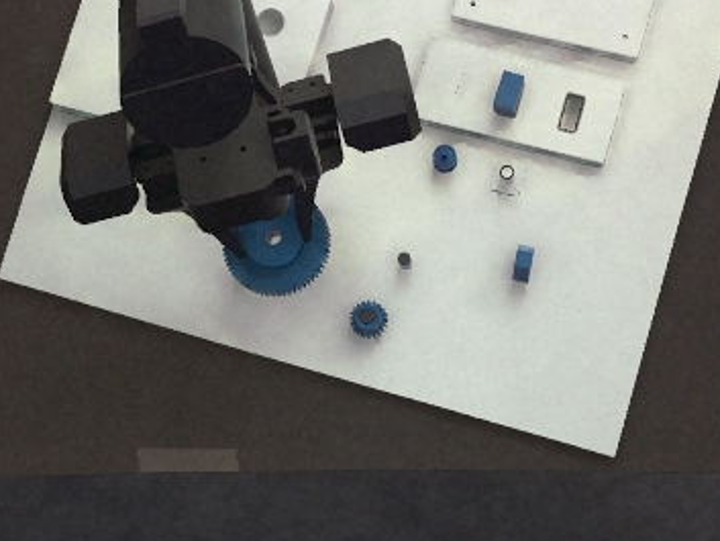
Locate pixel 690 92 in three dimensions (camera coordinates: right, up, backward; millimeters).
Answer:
(190, 102, -850)

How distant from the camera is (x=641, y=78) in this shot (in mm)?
855

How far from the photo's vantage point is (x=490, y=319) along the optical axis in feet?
2.761

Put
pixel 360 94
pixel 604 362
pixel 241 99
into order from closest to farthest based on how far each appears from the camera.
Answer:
pixel 241 99
pixel 360 94
pixel 604 362

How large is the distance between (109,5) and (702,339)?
40.6cm

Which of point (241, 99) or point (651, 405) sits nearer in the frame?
point (241, 99)

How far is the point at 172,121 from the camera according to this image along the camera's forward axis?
617 millimetres

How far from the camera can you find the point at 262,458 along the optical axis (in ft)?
2.785

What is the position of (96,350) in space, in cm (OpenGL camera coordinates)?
(-16.0, -4.8, -86.9)

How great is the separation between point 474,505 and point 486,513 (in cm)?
1.7

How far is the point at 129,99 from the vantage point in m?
0.606

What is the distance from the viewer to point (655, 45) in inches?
33.73

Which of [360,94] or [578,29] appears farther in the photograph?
[578,29]

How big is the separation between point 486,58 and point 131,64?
312mm

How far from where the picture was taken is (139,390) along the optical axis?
33.96 inches

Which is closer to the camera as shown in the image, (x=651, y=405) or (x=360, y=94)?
(x=360, y=94)

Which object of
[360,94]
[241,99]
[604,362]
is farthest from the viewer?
[604,362]

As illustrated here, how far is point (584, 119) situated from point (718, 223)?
97 mm

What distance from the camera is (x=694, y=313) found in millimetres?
837

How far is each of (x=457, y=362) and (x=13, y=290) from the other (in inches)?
10.92

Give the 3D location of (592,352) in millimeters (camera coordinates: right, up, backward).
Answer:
(132, -47, -833)

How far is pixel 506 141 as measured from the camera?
85.1cm

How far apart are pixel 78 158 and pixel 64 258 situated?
14.9 cm
